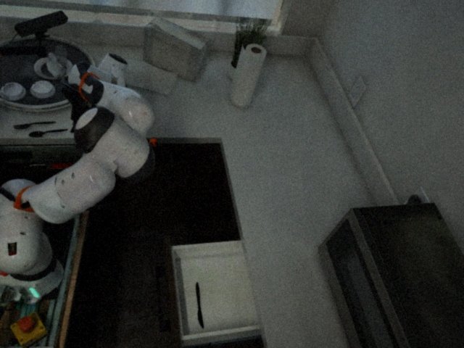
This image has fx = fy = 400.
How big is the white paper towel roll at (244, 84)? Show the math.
Real span ≈ 29.4 cm
Opposite edges: (238, 107), (255, 44)
Span in pixels = √((255 − 238)² + (107 − 44)²) = 65 px
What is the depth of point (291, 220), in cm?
149.7
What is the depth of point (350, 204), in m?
1.601
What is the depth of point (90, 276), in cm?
194.3
